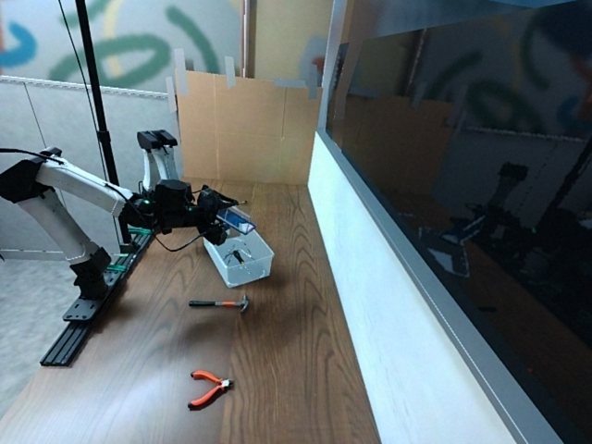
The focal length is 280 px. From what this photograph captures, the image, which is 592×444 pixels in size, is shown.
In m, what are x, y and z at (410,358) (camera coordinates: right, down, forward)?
(0.216, 0.258, 0.528)

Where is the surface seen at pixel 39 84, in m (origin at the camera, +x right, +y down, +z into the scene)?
(-1.355, -0.725, 1.473)

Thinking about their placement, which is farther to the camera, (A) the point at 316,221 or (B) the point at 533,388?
(A) the point at 316,221

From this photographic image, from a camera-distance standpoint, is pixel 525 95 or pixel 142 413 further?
pixel 142 413

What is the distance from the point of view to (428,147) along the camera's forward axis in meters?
0.569

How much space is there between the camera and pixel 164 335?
78.8 centimetres

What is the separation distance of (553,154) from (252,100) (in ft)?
4.883

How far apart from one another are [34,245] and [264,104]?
1887 millimetres

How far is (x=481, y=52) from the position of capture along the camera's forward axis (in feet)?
1.448

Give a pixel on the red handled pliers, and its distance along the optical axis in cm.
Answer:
(216, 388), 66.6 cm

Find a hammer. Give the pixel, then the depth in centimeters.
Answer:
(203, 303), 88.5 centimeters

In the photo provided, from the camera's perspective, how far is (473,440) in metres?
0.369

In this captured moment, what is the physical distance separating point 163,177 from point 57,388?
66.1 centimetres

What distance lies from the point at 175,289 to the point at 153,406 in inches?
14.73

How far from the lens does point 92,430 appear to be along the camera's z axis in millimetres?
580

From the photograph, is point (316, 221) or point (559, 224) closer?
point (559, 224)

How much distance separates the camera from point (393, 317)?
600mm

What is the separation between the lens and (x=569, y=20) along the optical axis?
12.34 inches

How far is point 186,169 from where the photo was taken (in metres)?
1.736
